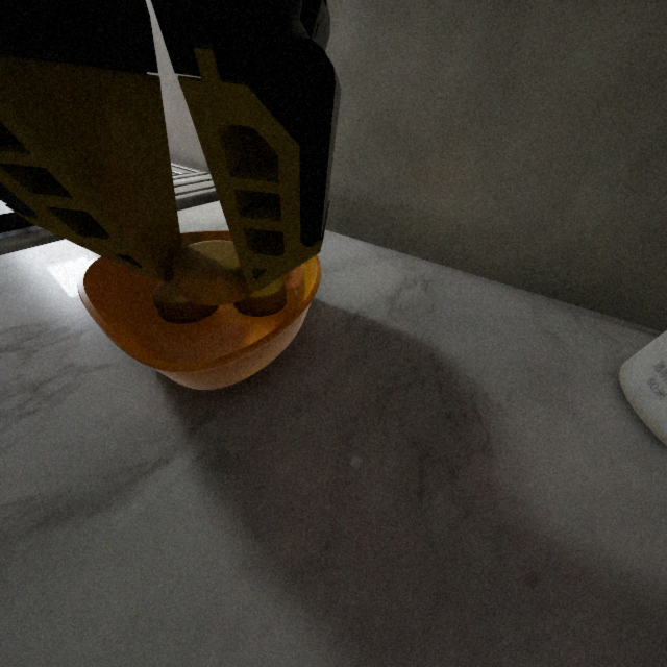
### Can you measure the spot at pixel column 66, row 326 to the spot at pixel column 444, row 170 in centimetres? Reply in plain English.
Measured point to point, the spot at pixel column 66, row 326 and the spot at pixel column 444, row 170 are 30cm apart.

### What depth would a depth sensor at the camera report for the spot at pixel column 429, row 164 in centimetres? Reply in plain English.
The range from the camera to the spot at pixel column 429, row 164 is 24cm.

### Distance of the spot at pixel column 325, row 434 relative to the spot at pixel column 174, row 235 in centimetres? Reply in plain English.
distance from the spot at pixel column 174, row 235 to the spot at pixel column 325, row 434 is roughly 9cm

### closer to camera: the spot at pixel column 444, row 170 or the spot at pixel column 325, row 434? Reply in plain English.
Between the spot at pixel column 444, row 170 and the spot at pixel column 325, row 434, the one closer to the camera is the spot at pixel column 325, row 434.

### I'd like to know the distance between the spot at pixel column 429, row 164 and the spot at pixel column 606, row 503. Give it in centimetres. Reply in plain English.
Measured in 3D, the distance from the spot at pixel column 429, row 164 to the spot at pixel column 606, row 503 is 26cm.

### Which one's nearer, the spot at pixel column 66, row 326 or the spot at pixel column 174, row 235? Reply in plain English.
Between the spot at pixel column 174, row 235 and the spot at pixel column 66, row 326, the nearer to the camera turns out to be the spot at pixel column 174, row 235.

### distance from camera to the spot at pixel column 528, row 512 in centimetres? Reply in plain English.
The distance from the camera to the spot at pixel column 528, row 512 comes out to 8cm.

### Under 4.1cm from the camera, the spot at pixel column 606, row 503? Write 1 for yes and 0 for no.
0

